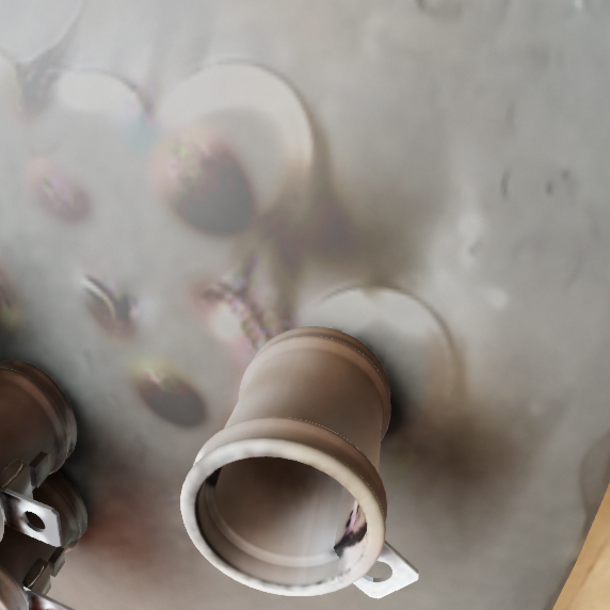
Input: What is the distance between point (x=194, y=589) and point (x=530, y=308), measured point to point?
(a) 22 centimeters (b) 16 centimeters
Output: a
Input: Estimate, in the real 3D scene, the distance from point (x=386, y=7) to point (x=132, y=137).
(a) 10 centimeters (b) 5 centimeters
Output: a
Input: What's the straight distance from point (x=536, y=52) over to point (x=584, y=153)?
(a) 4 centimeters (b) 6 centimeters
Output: a
